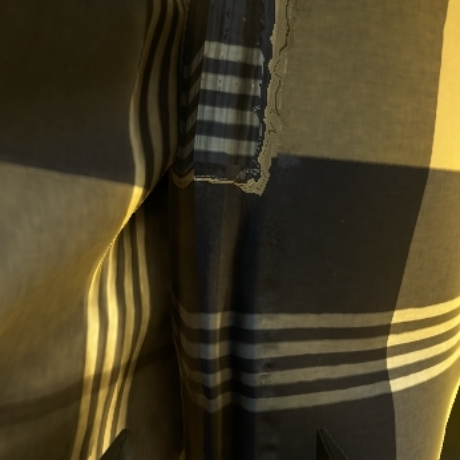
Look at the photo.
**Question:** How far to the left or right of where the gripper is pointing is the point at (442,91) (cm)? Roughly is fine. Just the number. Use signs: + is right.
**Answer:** +8

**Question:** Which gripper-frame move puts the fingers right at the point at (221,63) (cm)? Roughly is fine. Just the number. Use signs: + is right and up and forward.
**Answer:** +0, +13, +1

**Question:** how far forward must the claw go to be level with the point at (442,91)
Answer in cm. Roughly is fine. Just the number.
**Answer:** 3

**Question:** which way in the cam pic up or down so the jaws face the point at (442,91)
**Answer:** up

